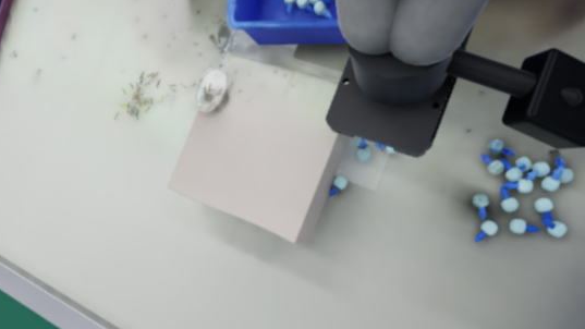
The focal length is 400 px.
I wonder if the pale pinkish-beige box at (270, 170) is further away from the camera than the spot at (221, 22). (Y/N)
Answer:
N
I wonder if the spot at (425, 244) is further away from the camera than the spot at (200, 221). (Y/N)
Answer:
N
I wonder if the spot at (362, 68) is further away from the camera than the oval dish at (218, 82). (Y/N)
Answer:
N
